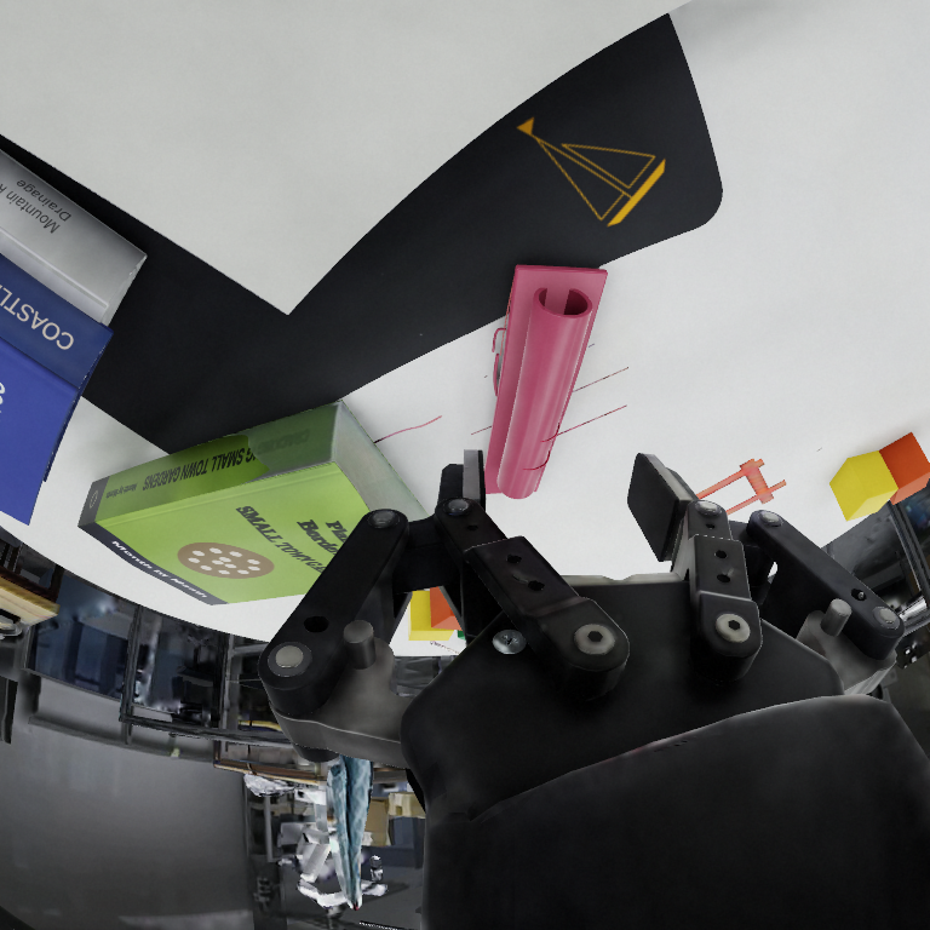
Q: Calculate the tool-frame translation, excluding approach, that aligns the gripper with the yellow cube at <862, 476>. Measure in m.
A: Right by 0.362 metres / down by 0.085 metres
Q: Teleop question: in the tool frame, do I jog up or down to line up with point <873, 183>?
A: Up
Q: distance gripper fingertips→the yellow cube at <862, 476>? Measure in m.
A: Roughly 0.406 metres
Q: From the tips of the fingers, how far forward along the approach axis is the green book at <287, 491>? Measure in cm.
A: Roughly 7.3 centimetres
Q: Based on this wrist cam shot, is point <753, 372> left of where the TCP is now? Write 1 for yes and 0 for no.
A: 0
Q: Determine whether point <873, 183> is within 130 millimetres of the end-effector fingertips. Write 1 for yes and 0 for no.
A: 0
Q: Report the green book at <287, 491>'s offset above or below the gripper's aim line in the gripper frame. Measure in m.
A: Down by 0.049 metres
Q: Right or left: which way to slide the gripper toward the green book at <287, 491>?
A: Left
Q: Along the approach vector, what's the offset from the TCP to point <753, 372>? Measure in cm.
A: Roughly 11.7 centimetres
